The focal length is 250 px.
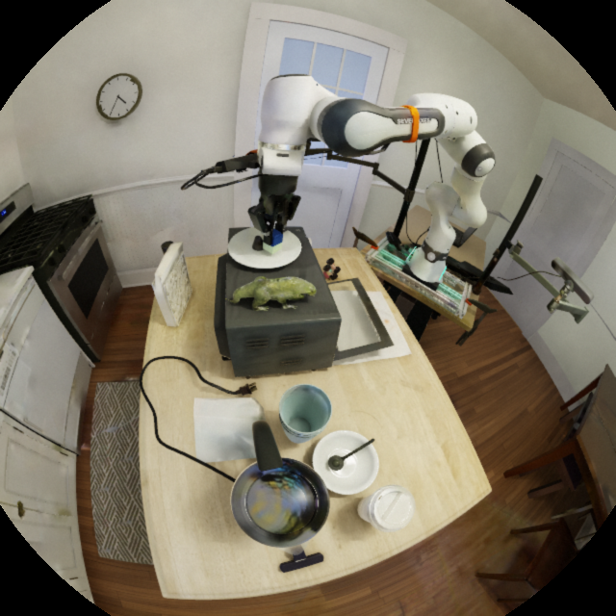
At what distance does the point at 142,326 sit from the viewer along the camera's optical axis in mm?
1629

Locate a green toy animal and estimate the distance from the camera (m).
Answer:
(256, 290), 0.425 m

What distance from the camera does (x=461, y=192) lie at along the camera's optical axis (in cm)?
65.2

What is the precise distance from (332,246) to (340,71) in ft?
4.870

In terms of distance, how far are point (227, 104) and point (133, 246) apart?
1.297 meters

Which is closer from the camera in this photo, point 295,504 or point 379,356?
point 295,504

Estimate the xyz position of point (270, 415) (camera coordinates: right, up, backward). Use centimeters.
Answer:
(-8.3, -23.9, -52.3)

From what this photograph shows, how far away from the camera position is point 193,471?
1.322 ft

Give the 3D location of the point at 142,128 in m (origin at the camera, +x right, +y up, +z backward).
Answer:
(-1.052, 1.144, -1.070)

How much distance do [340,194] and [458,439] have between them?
184.4 centimetres

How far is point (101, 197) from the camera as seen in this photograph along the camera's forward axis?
4.172 feet

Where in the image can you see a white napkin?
[231, 424]

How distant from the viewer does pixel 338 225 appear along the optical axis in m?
2.072

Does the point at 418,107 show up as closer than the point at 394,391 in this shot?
Yes

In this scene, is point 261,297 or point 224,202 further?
point 224,202

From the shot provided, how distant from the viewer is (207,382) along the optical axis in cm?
51.1

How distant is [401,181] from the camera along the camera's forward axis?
1872 mm

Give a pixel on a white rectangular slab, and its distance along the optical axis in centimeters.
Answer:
(173,287), 59.2 centimeters

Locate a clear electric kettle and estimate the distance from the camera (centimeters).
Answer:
(301, 502), 23.3 centimeters

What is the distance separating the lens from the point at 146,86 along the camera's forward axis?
34.31 inches

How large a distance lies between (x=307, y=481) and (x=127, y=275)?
2266 mm
